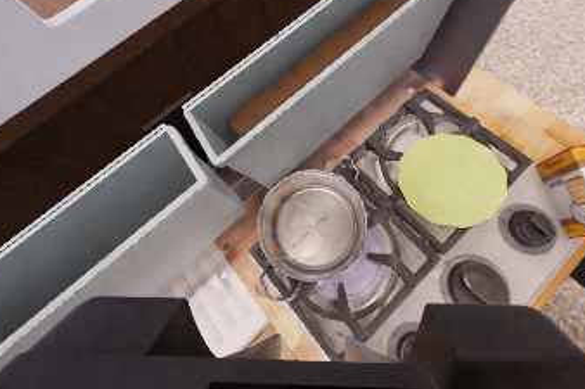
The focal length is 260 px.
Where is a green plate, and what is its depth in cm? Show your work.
Pixel: (466, 185)
Opposite edges: (398, 180), (506, 180)
Size in the image = 506 − 398 = 108 px
True size ≈ 9.8 cm
Depth = focal length × true size / size in the image = 260 × 9.8 / 108 = 23.6 cm
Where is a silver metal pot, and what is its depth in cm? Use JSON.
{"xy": [305, 215], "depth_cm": 26.3}
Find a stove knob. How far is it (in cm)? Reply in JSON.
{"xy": [527, 235], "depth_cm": 23.8}
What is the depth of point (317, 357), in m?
0.246
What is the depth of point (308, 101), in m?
0.175
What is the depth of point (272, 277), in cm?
25.5
